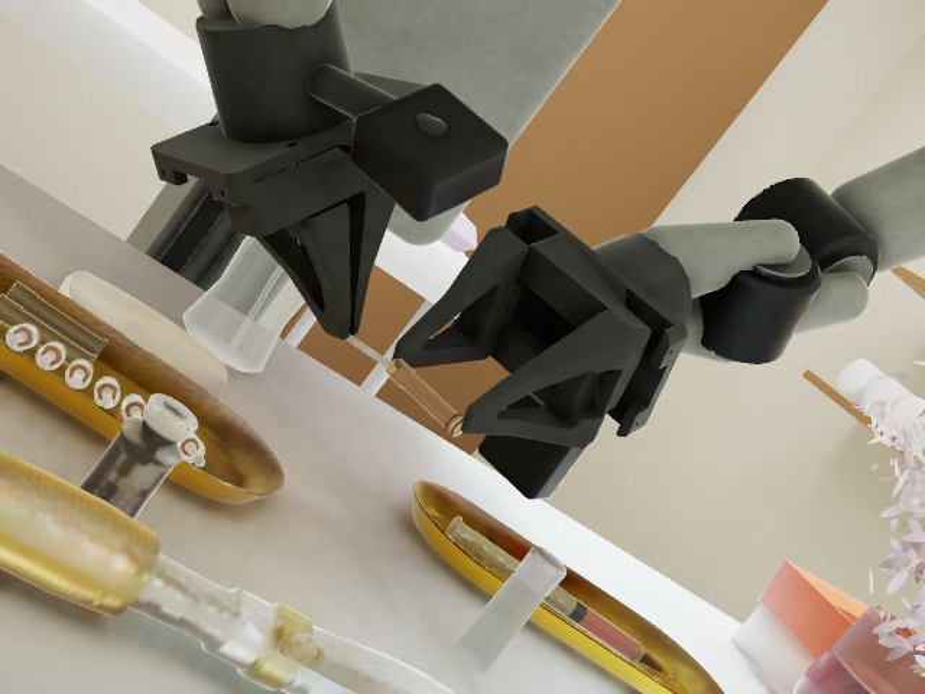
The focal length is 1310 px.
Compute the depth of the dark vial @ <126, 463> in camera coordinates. 404 mm.
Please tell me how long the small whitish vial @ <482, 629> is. 41 mm.
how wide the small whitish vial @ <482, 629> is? 17 mm.
